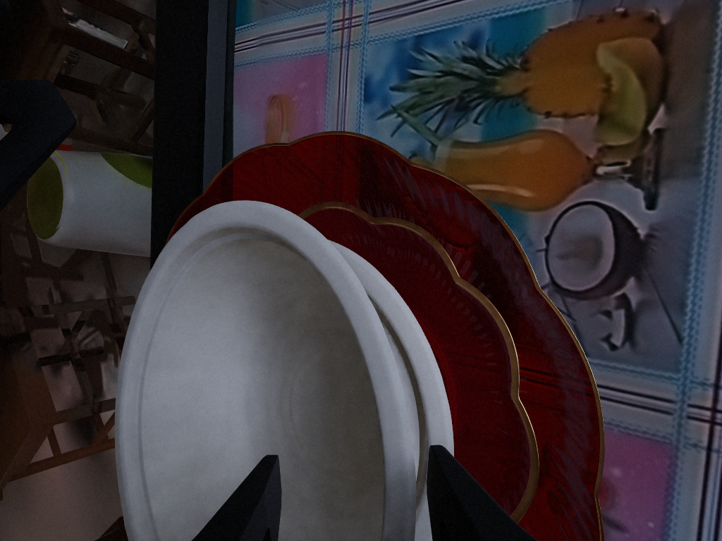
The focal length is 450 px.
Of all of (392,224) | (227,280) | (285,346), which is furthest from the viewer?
(285,346)

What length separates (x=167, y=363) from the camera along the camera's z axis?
19.9 centimetres

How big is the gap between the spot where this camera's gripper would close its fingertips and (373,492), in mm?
76

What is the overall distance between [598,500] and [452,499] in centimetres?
5.7

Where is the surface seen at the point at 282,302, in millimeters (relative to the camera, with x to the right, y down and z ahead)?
(-35, 14, 200)

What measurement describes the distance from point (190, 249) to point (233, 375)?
2.83 inches

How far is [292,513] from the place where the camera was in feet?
0.624

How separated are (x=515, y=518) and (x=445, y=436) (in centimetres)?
3.8

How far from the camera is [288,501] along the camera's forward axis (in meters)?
0.194

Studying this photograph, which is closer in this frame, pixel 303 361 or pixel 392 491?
pixel 392 491

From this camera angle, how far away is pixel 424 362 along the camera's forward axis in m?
0.138

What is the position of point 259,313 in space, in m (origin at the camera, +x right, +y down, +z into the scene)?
(-0.046, 0.020, 0.205)

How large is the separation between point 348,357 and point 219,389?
0.069 metres

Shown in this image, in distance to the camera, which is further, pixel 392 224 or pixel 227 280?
pixel 227 280

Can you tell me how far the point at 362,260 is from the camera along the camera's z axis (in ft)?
0.501

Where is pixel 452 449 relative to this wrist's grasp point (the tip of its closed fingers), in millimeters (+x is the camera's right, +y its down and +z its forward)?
(29, 6, 28)

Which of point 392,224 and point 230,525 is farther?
point 392,224

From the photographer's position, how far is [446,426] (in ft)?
0.441

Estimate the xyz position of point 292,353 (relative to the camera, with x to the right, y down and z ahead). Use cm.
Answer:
(-3.2, 3.8, 20.8)

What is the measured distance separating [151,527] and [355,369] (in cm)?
10.2

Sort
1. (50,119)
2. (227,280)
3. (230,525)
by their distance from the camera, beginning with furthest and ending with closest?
(227,280) → (50,119) → (230,525)

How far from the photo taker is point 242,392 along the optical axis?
21.4cm

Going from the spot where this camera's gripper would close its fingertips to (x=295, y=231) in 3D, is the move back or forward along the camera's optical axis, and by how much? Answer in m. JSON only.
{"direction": "forward", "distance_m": 0.023}

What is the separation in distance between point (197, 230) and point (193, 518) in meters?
0.119

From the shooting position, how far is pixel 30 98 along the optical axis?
128mm

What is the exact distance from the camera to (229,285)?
0.191 meters

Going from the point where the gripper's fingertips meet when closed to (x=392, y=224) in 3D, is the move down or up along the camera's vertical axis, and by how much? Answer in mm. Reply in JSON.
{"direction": "up", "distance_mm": 64}
